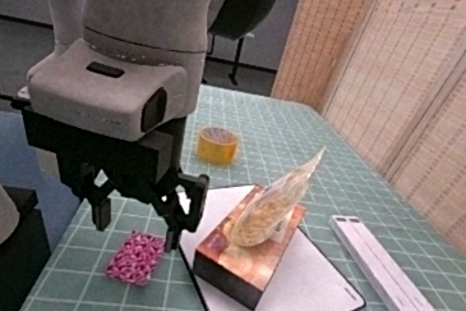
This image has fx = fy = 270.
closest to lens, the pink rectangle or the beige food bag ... The beige food bag.
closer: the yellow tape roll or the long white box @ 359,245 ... The long white box.
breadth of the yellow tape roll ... 8.9 centimeters.
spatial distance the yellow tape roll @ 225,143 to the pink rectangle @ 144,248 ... 31.0 centimeters.
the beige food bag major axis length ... 16.8 centimeters.
